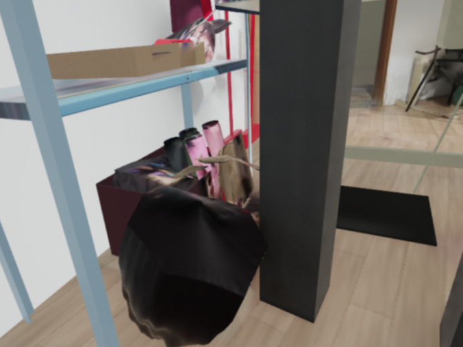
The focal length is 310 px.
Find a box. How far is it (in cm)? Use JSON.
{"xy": [127, 60], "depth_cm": 65.9}
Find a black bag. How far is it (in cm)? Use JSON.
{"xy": [181, 234], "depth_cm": 60.3}
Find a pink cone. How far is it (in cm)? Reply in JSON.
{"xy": [211, 141], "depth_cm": 108.4}
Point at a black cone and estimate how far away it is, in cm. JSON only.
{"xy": [176, 156], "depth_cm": 96.0}
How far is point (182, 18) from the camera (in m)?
0.998
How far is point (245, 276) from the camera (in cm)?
54.1
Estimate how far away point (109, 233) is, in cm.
100.2
